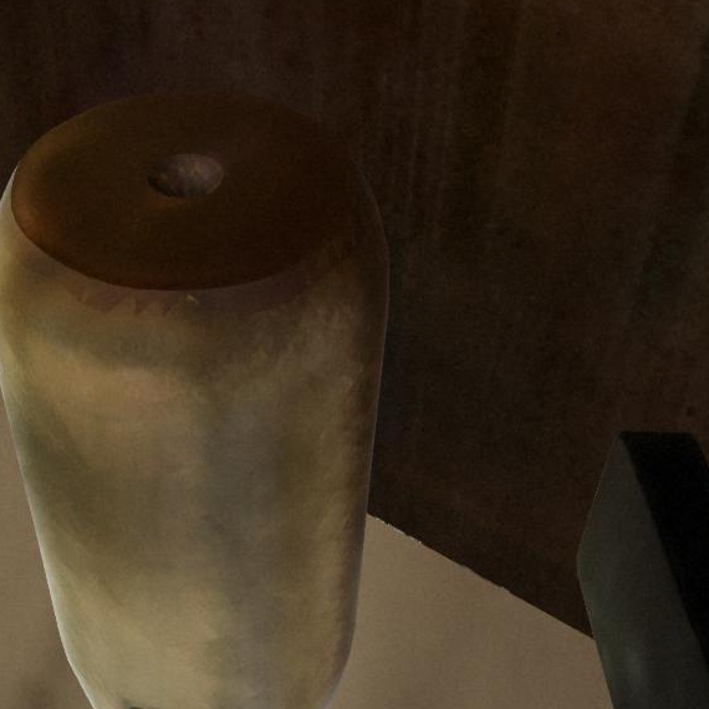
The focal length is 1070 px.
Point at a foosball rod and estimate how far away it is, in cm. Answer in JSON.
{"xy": [131, 279], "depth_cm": 7.9}
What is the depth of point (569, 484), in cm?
126.3
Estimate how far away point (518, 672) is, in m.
0.48
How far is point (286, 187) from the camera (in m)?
0.09
